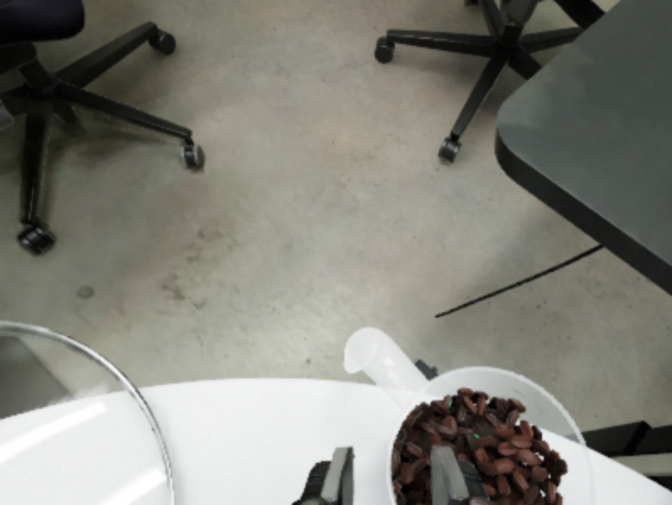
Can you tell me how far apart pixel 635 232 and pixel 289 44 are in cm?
142.2

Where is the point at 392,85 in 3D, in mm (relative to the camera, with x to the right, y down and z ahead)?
(182, -493, 1346)

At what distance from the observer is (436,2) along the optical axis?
4.997ft

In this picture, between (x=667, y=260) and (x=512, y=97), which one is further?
(x=512, y=97)

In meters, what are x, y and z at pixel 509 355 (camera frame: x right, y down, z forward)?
(0.407, 0.242, 0.939)

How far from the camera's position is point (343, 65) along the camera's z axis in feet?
4.553

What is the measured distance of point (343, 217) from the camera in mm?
1131

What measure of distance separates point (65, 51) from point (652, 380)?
5.944 ft

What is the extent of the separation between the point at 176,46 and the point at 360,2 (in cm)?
60.2

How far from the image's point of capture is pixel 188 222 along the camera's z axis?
3.728 feet

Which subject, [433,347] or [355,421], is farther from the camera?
[433,347]

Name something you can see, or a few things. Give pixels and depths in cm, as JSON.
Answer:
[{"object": "clear measuring cup", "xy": [411, 385], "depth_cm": 16.5}]

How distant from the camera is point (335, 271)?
105.8 centimetres

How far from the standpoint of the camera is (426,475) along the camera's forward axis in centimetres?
17.5

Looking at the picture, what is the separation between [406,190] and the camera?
45.89 inches

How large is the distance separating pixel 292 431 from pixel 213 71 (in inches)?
52.53

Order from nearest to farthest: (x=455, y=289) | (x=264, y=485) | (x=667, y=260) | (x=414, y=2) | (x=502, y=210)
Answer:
(x=667, y=260) < (x=264, y=485) < (x=455, y=289) < (x=502, y=210) < (x=414, y=2)

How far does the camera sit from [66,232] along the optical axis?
3.714 feet
